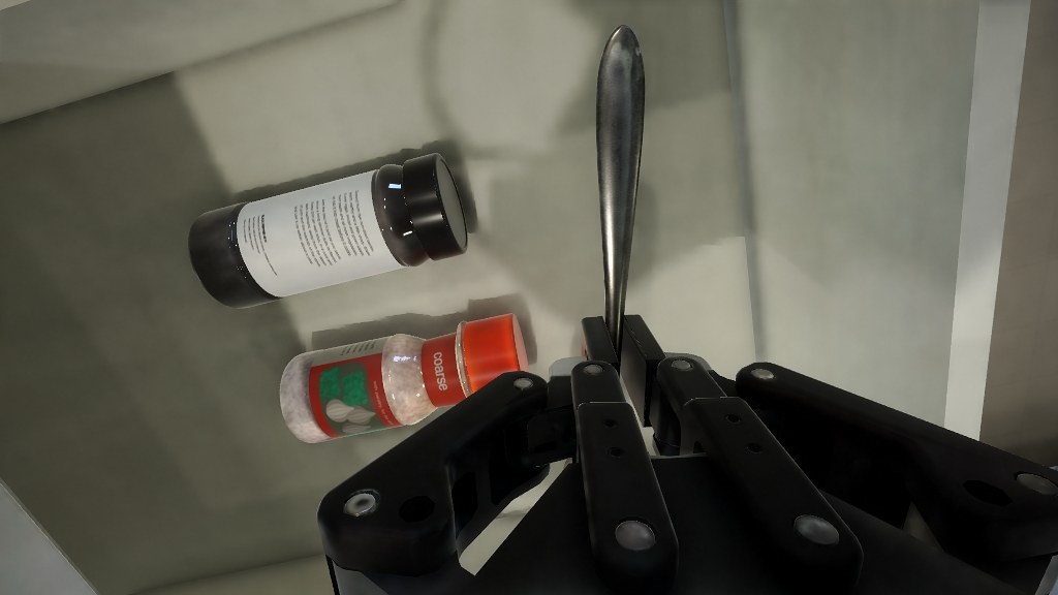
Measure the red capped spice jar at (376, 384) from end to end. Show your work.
Actual size ≈ 8.8 cm
Edge pixels: (280, 403), (466, 367)
Size in the image = sqrt((466 - 280)^2 + (403 - 367)^2) = 189 px
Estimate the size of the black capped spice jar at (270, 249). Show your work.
Actual size ≈ 9.1 cm
Edge pixels: (193, 270), (408, 213)
Size in the image = sqrt((408 - 193)^2 + (270 - 213)^2) = 222 px
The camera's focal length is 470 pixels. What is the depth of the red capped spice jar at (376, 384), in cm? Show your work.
Depth = focal length * actual size / size in the image = 470 * 8.8 / 189 = 21.9 cm
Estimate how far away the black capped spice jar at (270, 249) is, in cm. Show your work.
Depth = focal length * actual size / size in the image = 470 * 9.1 / 222 = 19.3 cm
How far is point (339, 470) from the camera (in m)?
0.287
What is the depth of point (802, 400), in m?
0.106
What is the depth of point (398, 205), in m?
0.186
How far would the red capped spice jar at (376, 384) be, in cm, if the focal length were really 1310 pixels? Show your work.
Depth = focal length * actual size / size in the image = 1310 * 8.8 / 189 = 61.0 cm
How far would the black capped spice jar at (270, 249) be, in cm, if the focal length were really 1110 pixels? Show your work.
Depth = focal length * actual size / size in the image = 1110 * 9.1 / 222 = 45.5 cm
